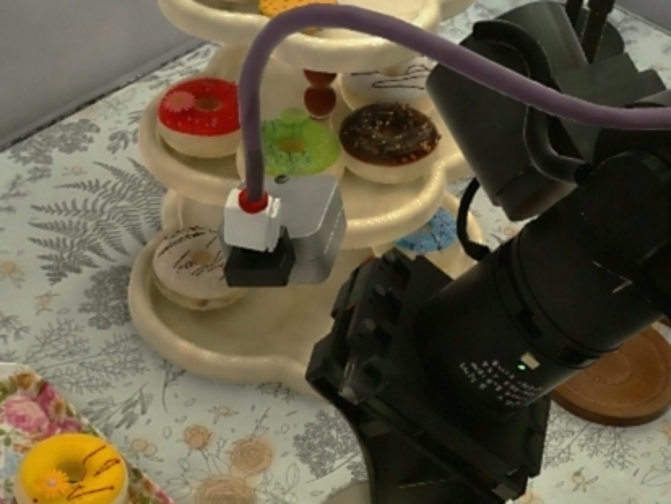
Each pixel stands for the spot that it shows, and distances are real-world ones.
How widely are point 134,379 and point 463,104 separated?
504mm

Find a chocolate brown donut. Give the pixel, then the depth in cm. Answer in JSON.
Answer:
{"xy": [371, 155], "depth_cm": 90.0}

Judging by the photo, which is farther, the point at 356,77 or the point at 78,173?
the point at 78,173

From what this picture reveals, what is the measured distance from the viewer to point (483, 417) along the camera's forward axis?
53.3cm

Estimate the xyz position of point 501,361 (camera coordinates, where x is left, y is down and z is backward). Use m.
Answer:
(-0.062, 0.041, -0.509)

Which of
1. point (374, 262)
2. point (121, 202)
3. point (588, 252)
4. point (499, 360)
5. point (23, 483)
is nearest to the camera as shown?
point (588, 252)

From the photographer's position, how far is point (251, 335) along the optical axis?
3.234ft

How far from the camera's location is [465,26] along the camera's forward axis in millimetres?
1332

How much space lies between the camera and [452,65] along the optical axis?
358 mm

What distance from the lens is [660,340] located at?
3.346ft

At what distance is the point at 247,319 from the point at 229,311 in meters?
0.015

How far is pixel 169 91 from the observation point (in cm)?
93.7

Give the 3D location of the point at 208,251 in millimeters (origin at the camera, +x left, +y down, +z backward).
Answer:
(93, -1, -1011)

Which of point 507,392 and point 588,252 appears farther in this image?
point 507,392

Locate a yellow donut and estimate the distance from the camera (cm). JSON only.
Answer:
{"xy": [44, 462], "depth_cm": 84.6}

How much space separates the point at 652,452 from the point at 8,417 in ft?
1.441

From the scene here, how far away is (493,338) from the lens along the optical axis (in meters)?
0.507

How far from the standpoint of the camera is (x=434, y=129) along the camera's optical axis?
3.027 feet

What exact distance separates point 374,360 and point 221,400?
44.2 cm
